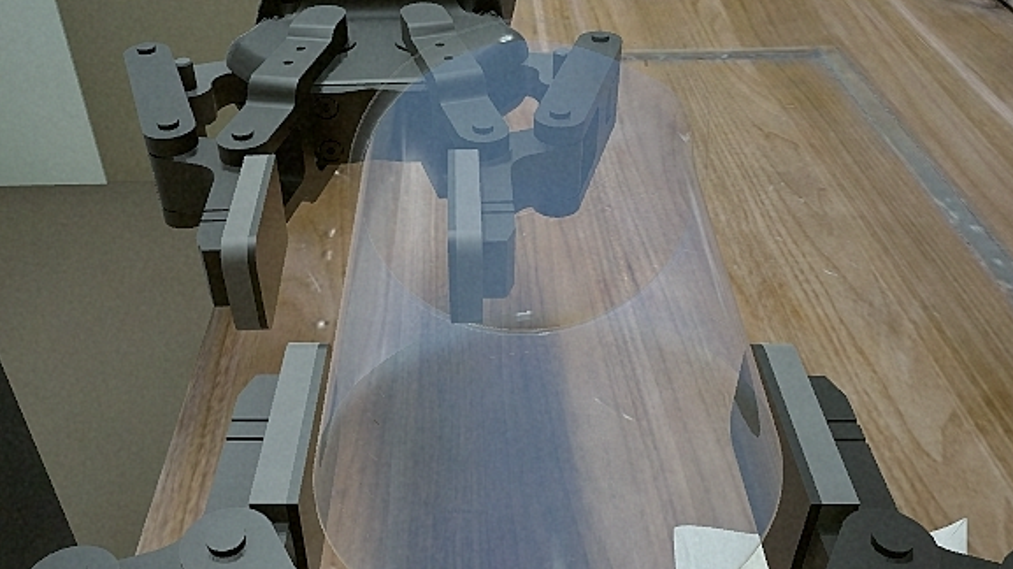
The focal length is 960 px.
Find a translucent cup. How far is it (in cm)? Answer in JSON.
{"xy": [599, 469], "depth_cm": 13.4}
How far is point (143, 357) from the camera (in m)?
1.859
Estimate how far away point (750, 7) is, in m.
0.906
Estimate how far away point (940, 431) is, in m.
0.466
